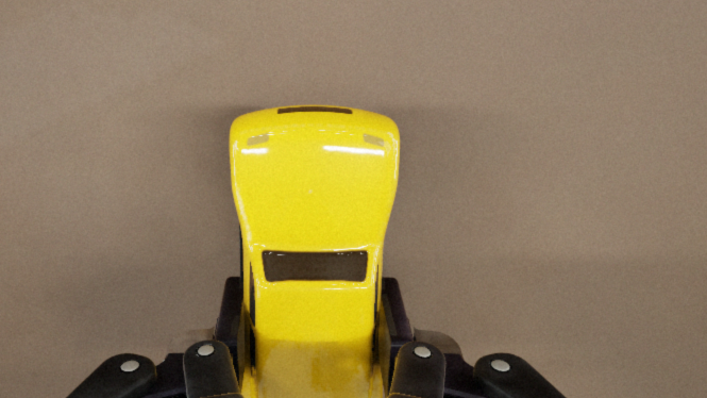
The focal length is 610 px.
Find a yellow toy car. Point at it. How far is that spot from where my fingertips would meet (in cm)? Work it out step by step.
Where the fingertips would meet: at (311, 301), depth ≈ 20.2 cm
Yellow toy car: at (340, 177), depth ≈ 16.4 cm
Forward = object depth − fingertip depth = 16.4 − 20.2 = -3.8 cm
Right of the fingertips ≈ 0.7 cm
Down from the fingertips ≈ -4.1 cm
Straight-line distance = √(forward² + right² + down²) = √((-3.8)² + 0.7² + (-4.1)²) = 5.6 cm
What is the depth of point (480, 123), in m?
0.238
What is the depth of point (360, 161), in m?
0.164
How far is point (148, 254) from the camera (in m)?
0.253
